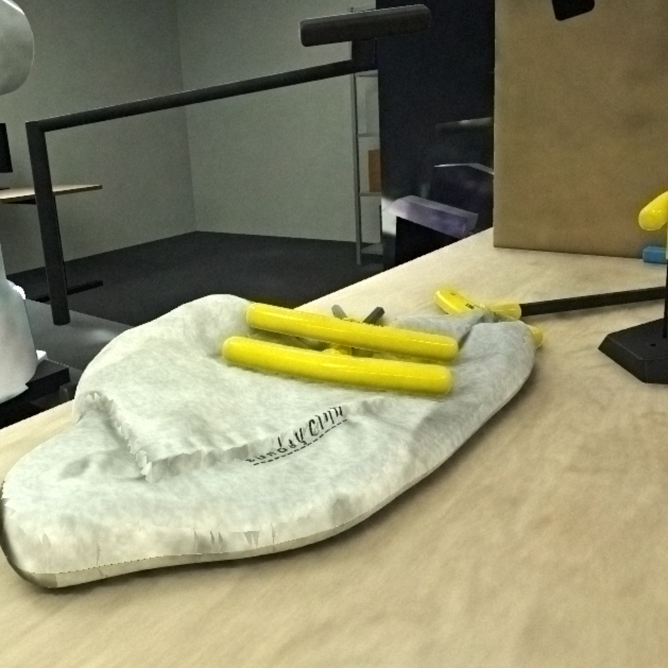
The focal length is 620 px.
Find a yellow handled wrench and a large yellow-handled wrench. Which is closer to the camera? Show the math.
Yellow handled wrench: pixel (388, 378), depth ~ 32.9 cm
Large yellow-handled wrench: pixel (446, 298), depth ~ 52.2 cm
Compare the depths: 32.9 < 52.2
Closer: yellow handled wrench
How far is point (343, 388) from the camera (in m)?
0.337
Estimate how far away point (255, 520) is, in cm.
23.7
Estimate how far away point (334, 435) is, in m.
0.284
